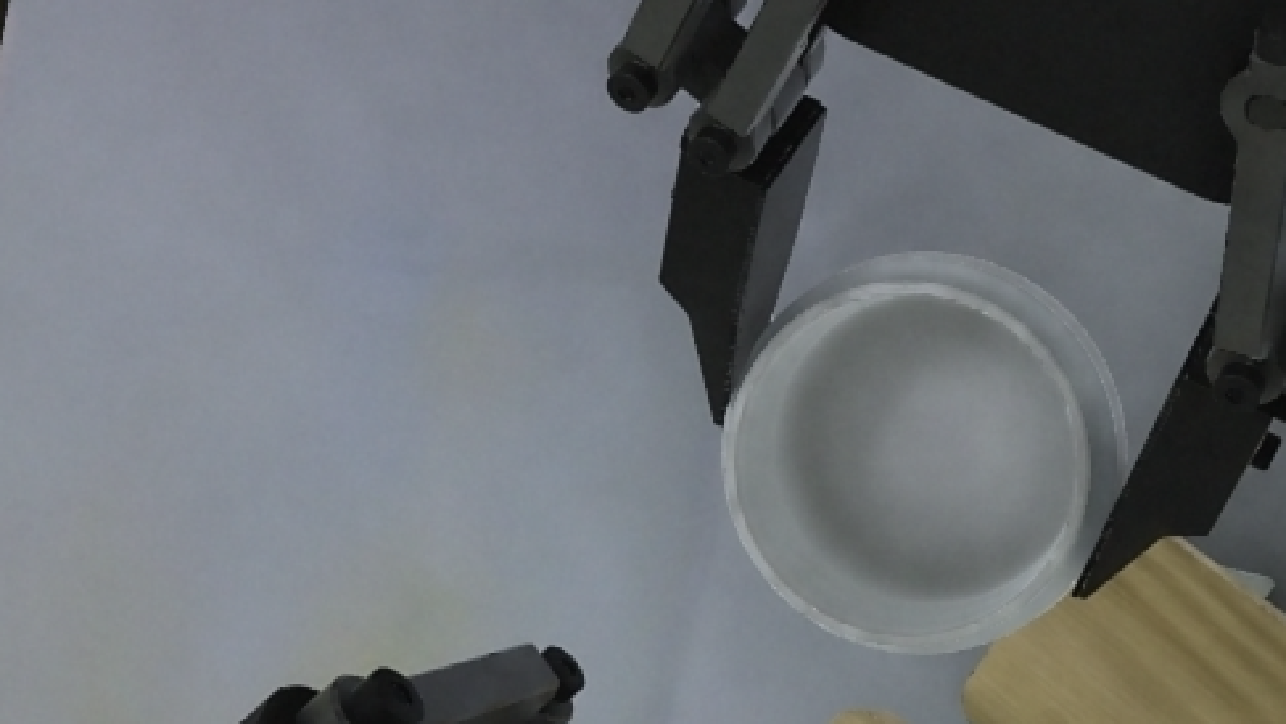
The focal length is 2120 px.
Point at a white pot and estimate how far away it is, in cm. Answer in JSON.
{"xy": [856, 476], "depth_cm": 35.1}
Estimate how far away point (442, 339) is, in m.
0.576
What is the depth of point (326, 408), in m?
0.596
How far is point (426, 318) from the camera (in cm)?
58.0
